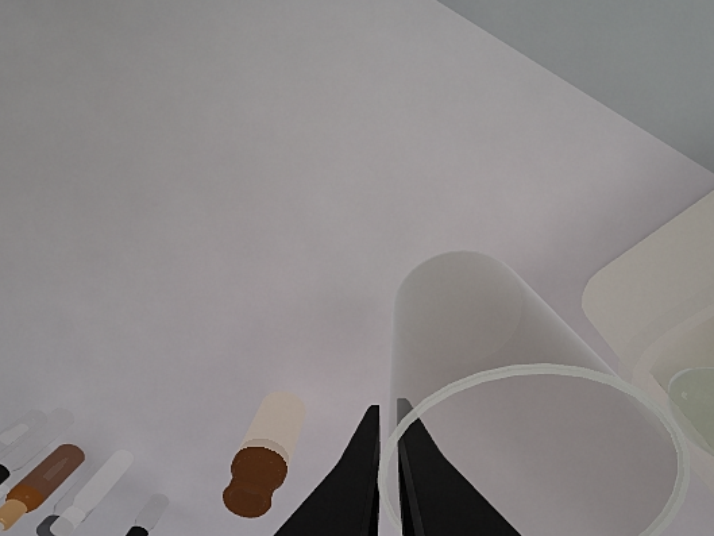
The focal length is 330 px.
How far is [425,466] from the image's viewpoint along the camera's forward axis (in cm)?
6.2

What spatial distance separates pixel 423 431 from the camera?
0.077 metres

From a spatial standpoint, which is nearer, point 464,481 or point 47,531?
point 464,481

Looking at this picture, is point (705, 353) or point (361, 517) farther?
point (705, 353)

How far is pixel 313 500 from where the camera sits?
0.058 m

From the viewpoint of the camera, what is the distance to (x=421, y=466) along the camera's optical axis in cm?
6.2

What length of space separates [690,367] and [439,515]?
324 mm

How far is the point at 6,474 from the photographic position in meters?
0.270

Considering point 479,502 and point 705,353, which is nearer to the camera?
point 479,502

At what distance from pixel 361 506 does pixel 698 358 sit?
1.080 feet

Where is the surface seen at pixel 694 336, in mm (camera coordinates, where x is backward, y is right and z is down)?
(-236, 261, 55)

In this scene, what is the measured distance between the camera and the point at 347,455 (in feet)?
0.237

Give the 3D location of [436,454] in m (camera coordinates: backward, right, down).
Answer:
(-0.067, 0.017, 0.040)

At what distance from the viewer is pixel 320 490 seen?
6.1cm

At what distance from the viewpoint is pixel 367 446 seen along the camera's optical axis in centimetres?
7.6
